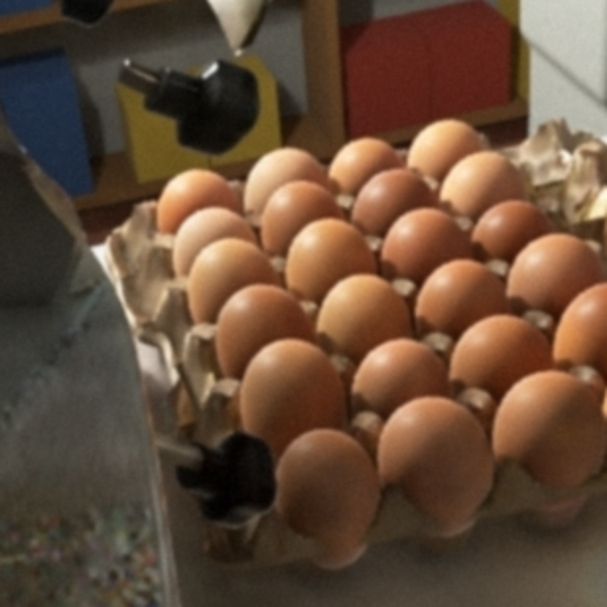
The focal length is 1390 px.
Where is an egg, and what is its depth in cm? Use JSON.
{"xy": [535, 416], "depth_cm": 54.2}
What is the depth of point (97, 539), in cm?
33.4
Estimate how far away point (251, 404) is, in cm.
57.8
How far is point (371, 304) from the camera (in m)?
0.617
